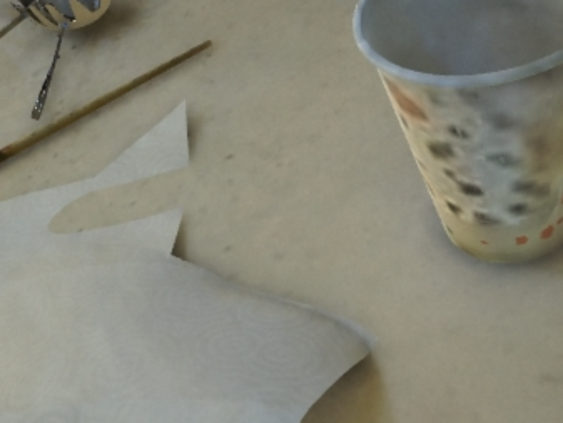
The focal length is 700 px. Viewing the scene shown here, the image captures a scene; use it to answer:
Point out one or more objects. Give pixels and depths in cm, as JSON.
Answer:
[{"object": "pasta server", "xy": [102, 0], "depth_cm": 51.2}, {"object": "wooden chopstick", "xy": [55, 126], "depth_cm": 46.1}, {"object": "speckled paper cup", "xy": [488, 17], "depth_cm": 27.8}]

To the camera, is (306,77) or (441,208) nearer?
(441,208)

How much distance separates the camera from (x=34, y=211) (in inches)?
16.32

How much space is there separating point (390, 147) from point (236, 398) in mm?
169

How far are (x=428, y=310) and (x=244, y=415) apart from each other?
0.096m

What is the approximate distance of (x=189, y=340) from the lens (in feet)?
0.903

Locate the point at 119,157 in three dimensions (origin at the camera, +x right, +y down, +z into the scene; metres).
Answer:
(-0.096, -0.032, 0.418)

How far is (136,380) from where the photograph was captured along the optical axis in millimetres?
257

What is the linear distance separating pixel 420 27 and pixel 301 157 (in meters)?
0.117

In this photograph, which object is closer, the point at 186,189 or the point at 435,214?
the point at 435,214

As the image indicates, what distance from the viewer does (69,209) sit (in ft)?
1.338

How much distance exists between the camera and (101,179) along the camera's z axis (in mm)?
415

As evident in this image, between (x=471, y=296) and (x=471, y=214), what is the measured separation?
3.8 cm

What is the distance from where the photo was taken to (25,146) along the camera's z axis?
0.460 meters

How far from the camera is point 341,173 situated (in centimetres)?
35.7

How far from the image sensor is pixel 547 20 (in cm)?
26.7

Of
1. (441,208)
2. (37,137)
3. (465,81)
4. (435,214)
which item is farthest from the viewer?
(37,137)

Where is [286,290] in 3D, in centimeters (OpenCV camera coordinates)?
(0.2, 3.6, 31.9)
